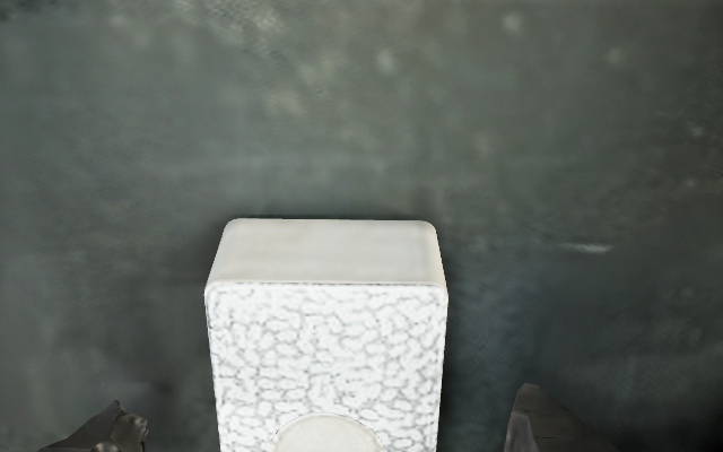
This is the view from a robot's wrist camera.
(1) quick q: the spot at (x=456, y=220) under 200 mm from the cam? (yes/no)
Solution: Yes
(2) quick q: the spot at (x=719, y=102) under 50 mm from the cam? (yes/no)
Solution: No
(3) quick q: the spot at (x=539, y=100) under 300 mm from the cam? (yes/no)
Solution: Yes
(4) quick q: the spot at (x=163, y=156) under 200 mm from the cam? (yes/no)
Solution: Yes
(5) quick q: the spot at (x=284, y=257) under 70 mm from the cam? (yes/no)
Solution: No
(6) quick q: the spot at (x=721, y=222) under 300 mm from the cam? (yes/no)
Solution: Yes
